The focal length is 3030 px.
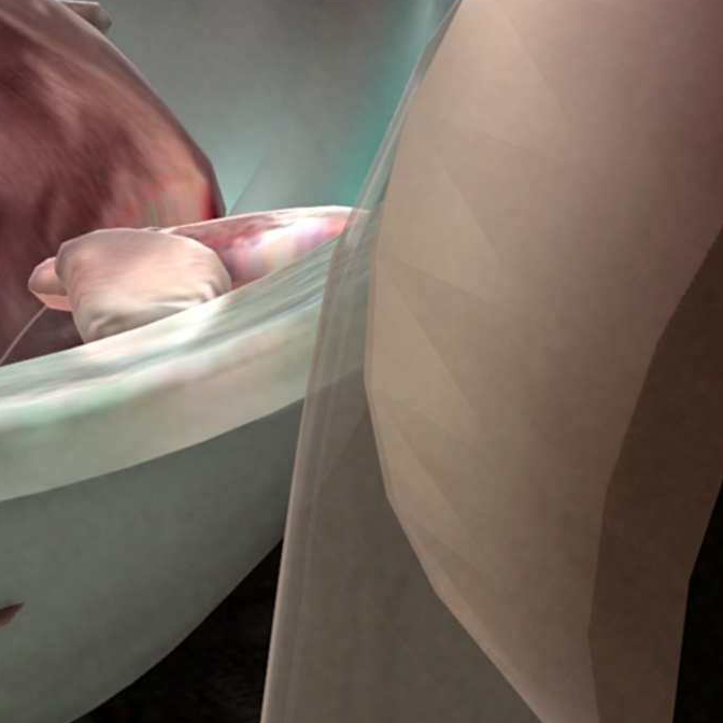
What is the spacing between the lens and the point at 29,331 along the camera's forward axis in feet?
2.00

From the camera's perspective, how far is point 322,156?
2.401 ft

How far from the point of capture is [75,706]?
22.99 inches

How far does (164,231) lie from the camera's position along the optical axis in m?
0.59

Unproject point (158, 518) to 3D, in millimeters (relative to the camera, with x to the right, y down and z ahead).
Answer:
(-36, 28, 541)

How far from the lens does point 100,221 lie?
651 millimetres

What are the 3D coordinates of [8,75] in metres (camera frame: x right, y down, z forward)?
(-0.077, -0.062, 0.659)

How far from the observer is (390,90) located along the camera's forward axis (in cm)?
70.3

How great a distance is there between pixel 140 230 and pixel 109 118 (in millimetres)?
97

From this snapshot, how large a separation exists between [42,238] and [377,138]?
103 mm

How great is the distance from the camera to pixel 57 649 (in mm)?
549

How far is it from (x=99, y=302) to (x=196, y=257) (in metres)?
0.03

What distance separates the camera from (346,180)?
0.72 metres

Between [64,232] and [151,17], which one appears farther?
[151,17]

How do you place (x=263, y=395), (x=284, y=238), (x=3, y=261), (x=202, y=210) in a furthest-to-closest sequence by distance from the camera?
(x=202, y=210), (x=3, y=261), (x=284, y=238), (x=263, y=395)

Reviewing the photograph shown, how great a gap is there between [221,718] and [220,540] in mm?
117

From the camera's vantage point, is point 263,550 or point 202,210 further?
point 202,210

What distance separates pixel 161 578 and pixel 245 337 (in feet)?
0.22

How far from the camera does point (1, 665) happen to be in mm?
541

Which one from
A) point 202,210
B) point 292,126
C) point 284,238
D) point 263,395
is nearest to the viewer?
point 263,395

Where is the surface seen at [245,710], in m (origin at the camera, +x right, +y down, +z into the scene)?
(-0.026, 0.078, 0.677)

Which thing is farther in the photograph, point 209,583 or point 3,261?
point 3,261

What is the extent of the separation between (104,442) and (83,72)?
202 mm
